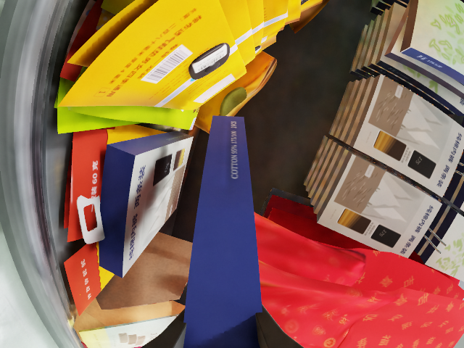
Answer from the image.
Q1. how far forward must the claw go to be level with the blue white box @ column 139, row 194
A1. 113 millimetres

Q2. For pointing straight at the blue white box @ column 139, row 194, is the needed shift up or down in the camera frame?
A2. up

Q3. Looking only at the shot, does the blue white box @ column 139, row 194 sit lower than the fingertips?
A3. no

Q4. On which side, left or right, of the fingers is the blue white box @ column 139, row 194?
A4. left

